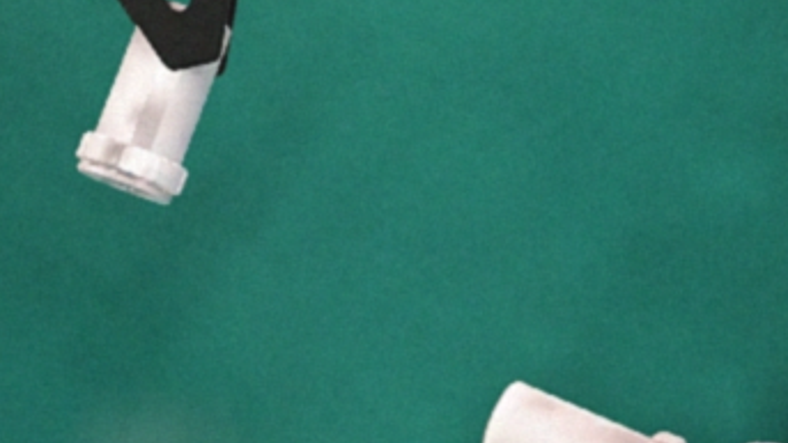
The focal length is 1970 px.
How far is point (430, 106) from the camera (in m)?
0.653
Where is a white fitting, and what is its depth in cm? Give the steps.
Position in the image: (134, 136)
Opposite edges: (113, 88), (199, 116)
Size in the image = √((199 - 113)² + (116 - 88)²) = 90 px
Actual size ≈ 2.4 cm
Distance = focal length · actual size / size in the image = 1970 · 2.4 / 90 = 52.5 cm
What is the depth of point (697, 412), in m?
0.552
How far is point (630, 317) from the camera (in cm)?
58.0
